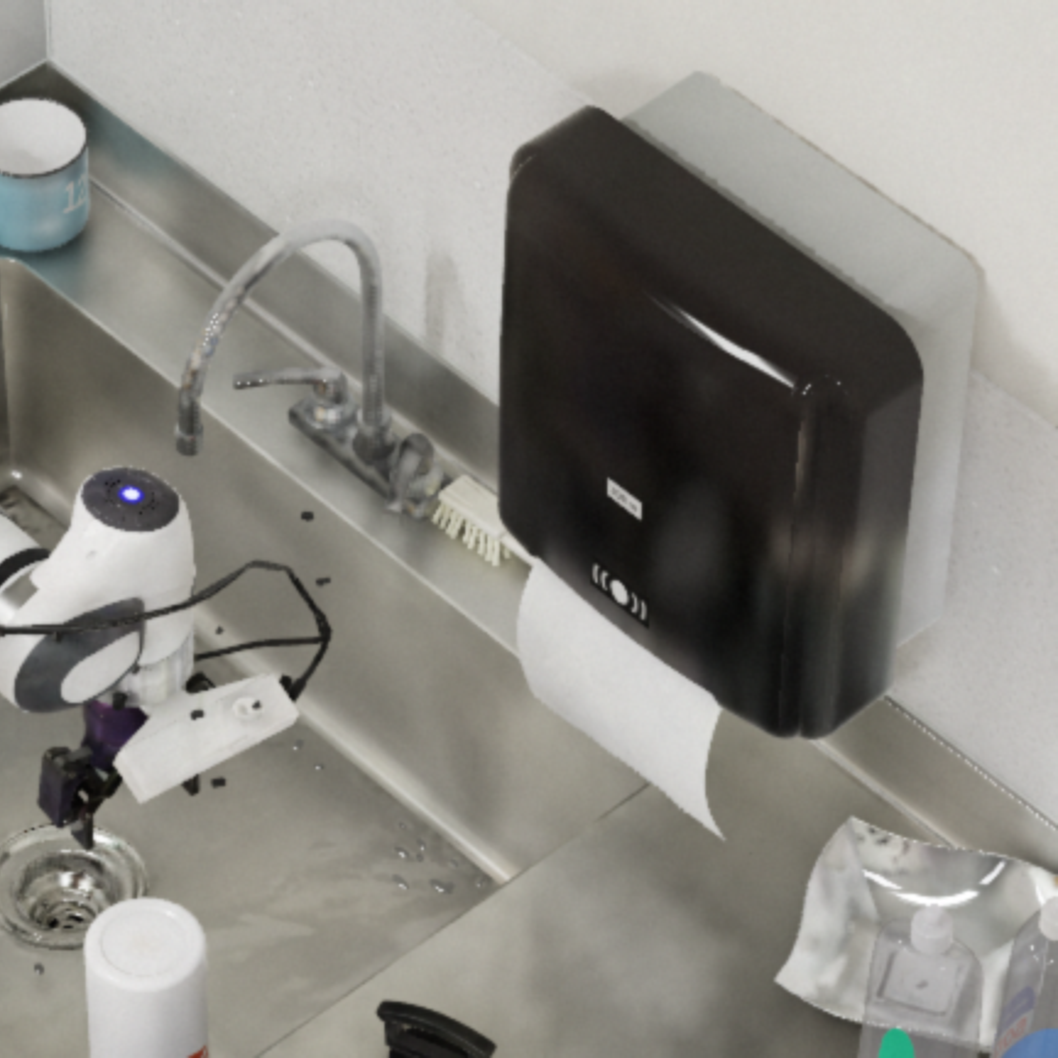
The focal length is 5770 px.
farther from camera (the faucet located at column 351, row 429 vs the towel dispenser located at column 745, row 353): The faucet
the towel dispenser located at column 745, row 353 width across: 33 cm
